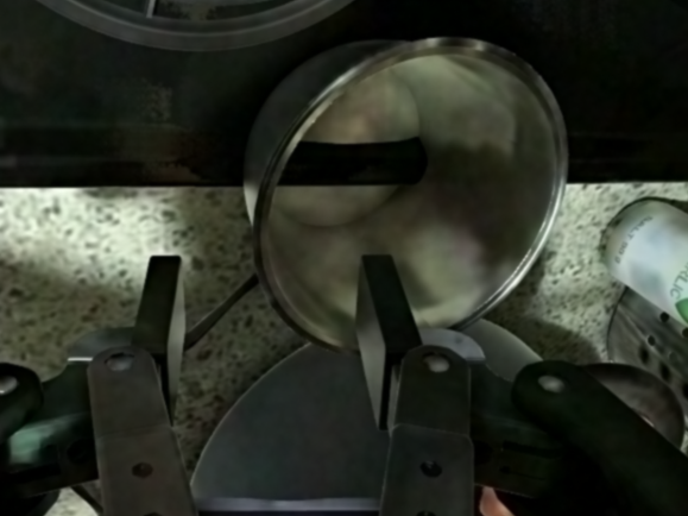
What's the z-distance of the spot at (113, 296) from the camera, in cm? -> About 31.9 cm.
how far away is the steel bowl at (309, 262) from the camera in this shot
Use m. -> About 0.268 m.
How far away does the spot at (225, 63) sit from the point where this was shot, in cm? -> About 23.6 cm.
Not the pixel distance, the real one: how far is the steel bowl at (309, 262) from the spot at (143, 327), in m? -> About 0.133 m.
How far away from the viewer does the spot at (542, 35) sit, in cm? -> About 28.2 cm.
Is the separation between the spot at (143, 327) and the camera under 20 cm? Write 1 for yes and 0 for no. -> 1
